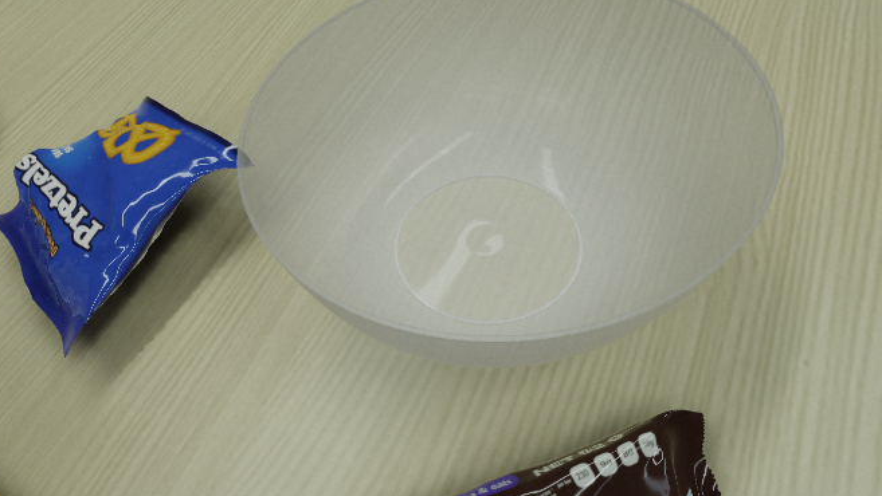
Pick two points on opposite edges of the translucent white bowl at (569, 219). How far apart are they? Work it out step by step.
True size ≈ 20.2 cm
Opposite edges: (287, 271), (741, 44)
Size in pixels = sqrt((741 - 287)^2 + (271 - 44)^2) = 508 px
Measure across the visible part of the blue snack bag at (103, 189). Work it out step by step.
True size ≈ 12.0 cm
Opposite edges: (24, 279), (174, 112)
Size in pixels = sqrt((174 - 24)^2 + (279 - 112)^2) = 224 px
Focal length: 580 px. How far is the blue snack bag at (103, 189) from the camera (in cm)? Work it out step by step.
Depth = focal length * true size / size in pixels = 580 * 12.0 / 224 = 31.1 cm
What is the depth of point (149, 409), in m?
0.275
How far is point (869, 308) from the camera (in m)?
0.246
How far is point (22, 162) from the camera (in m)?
0.328
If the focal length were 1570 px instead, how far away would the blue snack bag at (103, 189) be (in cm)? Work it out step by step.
Depth = focal length * true size / size in pixels = 1570 * 12.0 / 224 = 84.1 cm
